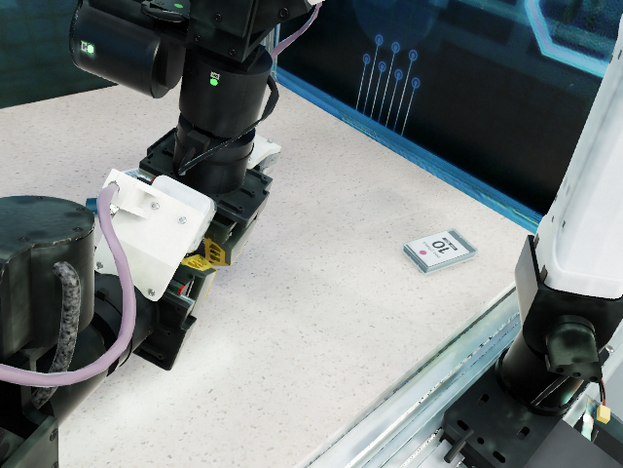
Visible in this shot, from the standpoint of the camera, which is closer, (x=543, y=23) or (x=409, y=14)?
(x=543, y=23)

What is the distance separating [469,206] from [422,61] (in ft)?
0.818

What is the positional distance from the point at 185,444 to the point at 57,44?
663 millimetres

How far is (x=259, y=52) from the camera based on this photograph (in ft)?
1.095

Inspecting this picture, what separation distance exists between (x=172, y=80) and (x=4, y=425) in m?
0.233

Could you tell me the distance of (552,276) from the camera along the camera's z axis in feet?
1.166

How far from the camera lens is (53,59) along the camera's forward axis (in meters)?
0.789

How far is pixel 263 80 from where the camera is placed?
1.095 feet

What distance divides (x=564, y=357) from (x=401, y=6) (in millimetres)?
613

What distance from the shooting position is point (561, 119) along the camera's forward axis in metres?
0.675

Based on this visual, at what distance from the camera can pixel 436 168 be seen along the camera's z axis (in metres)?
0.854

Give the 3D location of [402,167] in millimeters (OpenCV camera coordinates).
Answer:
(142, -104, 784)

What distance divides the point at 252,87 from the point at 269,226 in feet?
1.035

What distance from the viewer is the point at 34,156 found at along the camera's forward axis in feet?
2.252

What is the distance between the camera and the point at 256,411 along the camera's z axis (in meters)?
0.436

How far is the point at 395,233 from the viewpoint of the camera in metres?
0.653

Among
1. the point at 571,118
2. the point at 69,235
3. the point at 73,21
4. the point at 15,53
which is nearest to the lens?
the point at 69,235

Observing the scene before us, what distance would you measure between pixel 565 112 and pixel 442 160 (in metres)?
0.212

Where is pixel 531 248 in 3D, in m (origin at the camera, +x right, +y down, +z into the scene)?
(0.173, 0.011, 0.395)

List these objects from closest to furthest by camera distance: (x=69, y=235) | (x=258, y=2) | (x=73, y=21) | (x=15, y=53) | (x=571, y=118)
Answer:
(x=69, y=235) → (x=258, y=2) → (x=73, y=21) → (x=571, y=118) → (x=15, y=53)

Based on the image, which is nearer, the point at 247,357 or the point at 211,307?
the point at 247,357

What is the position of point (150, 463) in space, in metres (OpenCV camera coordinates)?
(-0.125, 0.178, 0.392)

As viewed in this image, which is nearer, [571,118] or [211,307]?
[211,307]
